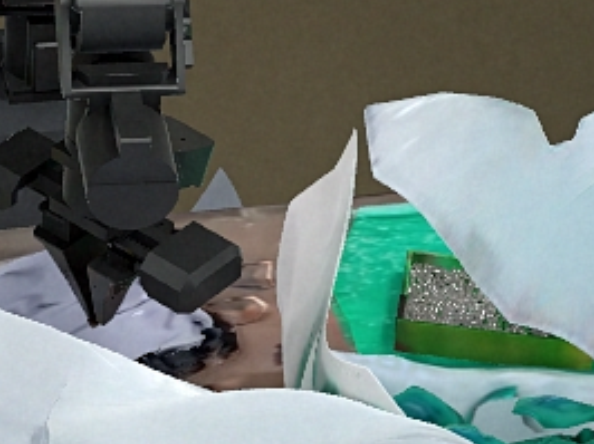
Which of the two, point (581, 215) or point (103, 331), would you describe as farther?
point (103, 331)

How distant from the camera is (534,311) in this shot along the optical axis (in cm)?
211.0

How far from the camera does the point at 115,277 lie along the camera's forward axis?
2342 mm

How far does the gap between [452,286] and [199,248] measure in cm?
26.1

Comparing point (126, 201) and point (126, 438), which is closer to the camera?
point (126, 438)

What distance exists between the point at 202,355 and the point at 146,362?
0.131ft

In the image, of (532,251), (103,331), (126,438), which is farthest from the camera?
(103,331)

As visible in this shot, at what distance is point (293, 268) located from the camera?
7.796 ft

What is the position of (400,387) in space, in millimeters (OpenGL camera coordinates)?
(69, -110, -2448)

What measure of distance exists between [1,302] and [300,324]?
251mm

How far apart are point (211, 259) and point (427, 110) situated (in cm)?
16.6

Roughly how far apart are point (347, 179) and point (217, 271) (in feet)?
0.329

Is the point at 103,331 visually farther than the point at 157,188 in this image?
Yes

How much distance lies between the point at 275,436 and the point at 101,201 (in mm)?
406

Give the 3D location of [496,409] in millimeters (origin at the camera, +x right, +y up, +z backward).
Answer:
(133, -124, -2439)

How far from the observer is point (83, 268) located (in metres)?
2.385

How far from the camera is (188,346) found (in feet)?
8.094

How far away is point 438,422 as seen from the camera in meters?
2.393

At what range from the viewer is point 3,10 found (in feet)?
8.745

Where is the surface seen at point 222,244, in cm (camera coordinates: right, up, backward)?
(-4.8, -1.4, -232.8)

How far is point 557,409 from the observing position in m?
2.399

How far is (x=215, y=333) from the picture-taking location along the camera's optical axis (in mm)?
2479

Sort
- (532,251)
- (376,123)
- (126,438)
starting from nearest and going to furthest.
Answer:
(126,438)
(532,251)
(376,123)
